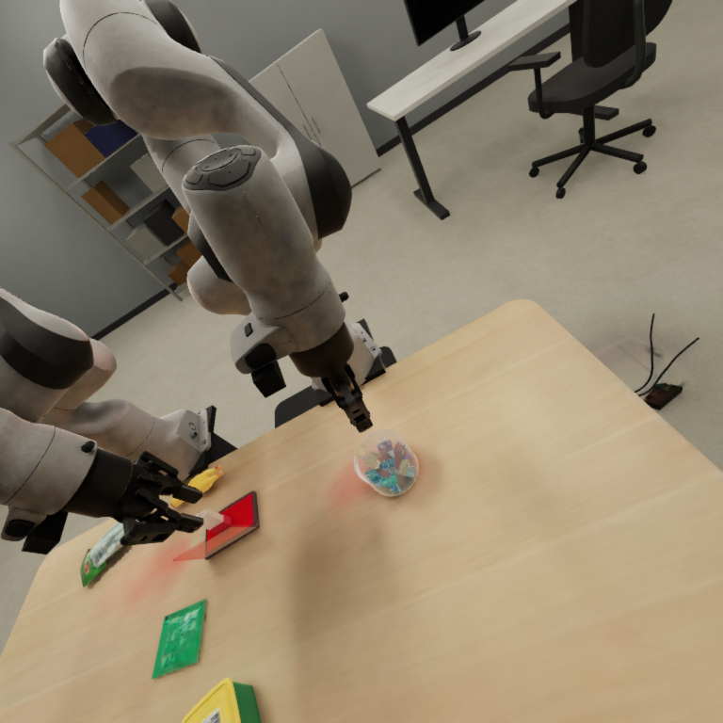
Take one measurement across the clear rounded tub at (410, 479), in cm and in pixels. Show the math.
Actual span: about 8.3 cm
Edge pixels: (382, 494), (417, 458)
Span in the image = sqrt((417 - 382)^2 + (494 - 458)^2) = 50 px
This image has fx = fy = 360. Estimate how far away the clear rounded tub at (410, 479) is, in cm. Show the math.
Depth = focal length * actual span / span in the image = 360 * 8.3 / 50 = 59.8 cm
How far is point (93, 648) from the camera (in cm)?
70.3
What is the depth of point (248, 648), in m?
0.562
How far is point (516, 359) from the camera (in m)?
0.661
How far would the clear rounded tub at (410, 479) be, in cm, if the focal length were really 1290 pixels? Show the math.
Depth = focal length * actual span / span in the image = 1290 * 8.3 / 50 = 214.1 cm
